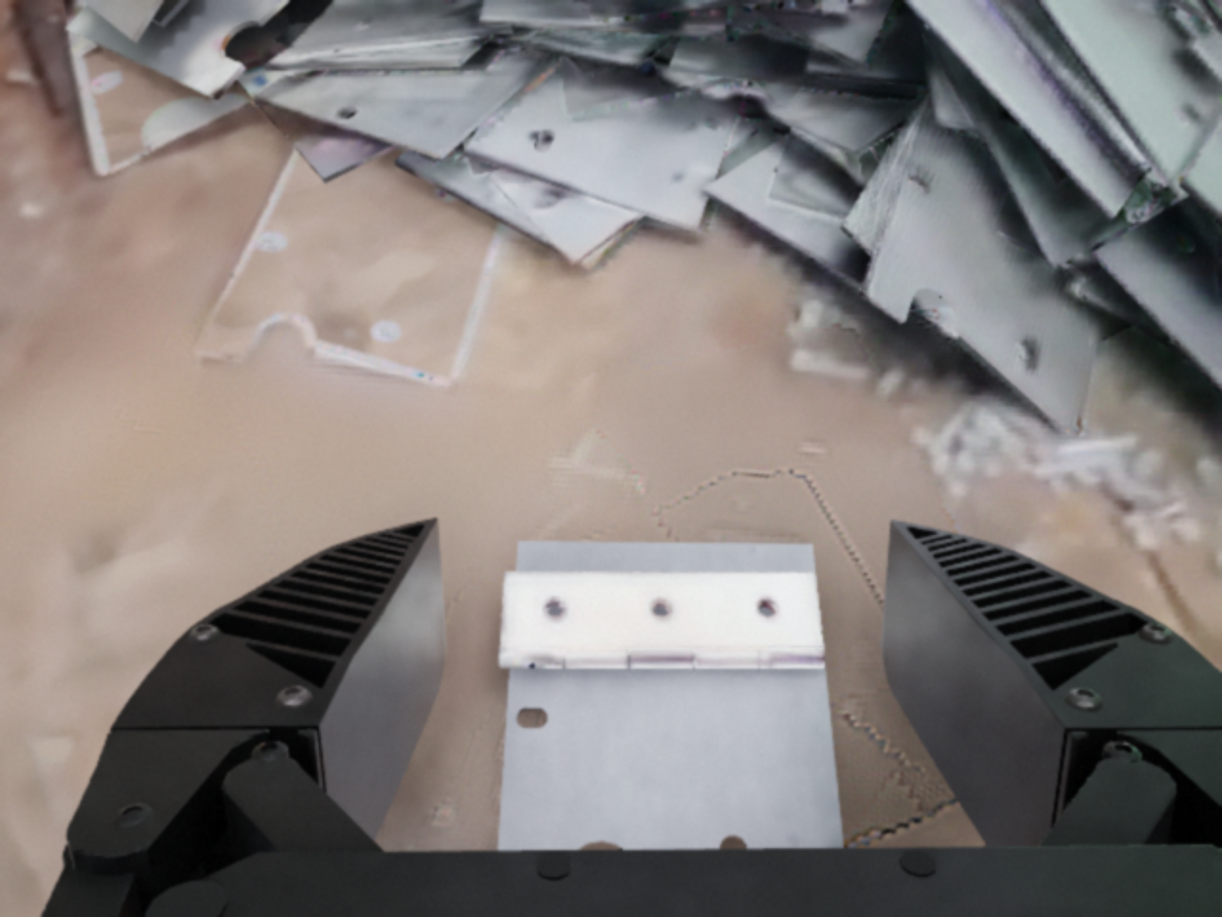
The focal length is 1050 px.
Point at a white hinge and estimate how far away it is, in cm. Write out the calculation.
Location: (598, 610)
Endpoints: (502, 619), (820, 619)
Size in pixels = 820 - 502 = 318 px
Actual size: about 5.8 cm
Distance from the camera = focal length * actual size / size in pixels = 1050 * 5.8 / 318 = 19.2 cm
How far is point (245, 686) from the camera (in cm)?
11.8
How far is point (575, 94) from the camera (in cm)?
25.5
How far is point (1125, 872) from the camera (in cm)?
7.0
